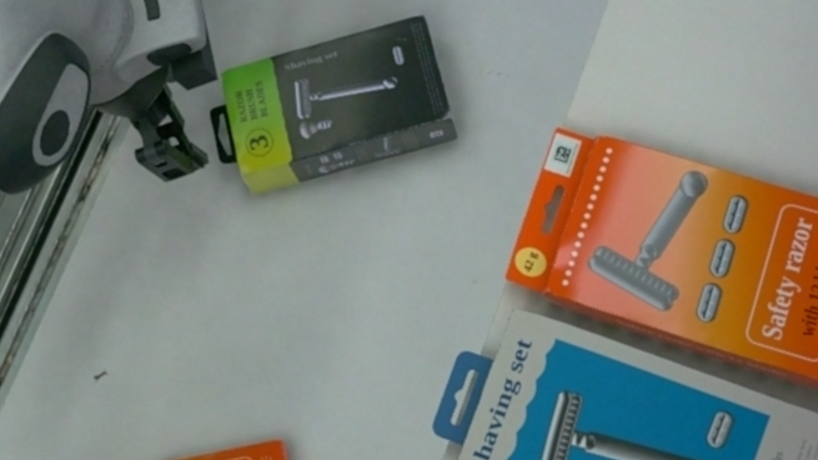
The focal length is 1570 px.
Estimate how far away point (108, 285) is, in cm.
137.3
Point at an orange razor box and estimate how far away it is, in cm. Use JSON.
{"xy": [688, 243], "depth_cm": 88.3}
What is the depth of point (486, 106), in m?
1.342
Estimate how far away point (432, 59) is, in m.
1.311
